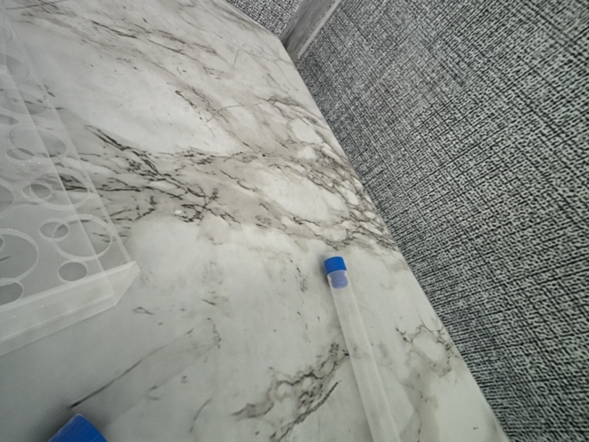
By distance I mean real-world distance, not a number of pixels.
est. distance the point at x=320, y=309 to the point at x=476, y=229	26 centimetres
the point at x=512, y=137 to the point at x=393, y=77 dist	18 centimetres
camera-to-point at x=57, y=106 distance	13 centimetres
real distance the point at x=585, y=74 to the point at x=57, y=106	44 centimetres
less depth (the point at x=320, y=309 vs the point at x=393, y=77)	the point at x=320, y=309
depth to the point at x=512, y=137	32 centimetres
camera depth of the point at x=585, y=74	28 centimetres
